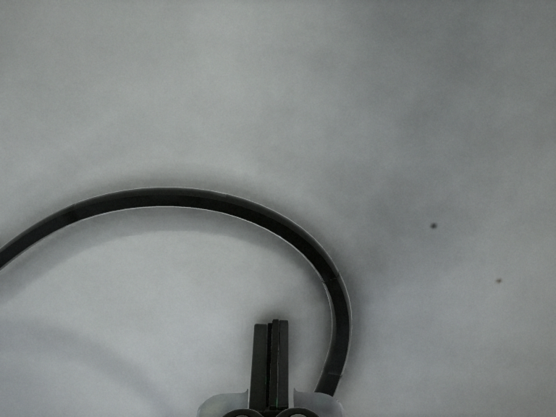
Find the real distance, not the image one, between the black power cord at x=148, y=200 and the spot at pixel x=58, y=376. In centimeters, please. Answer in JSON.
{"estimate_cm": 7.6}
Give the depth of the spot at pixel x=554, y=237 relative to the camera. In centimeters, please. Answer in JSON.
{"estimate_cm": 15.9}
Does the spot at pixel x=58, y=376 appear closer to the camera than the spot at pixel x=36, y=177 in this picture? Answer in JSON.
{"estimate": false}
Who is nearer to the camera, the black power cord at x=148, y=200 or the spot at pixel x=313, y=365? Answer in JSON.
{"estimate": "black power cord at x=148, y=200"}
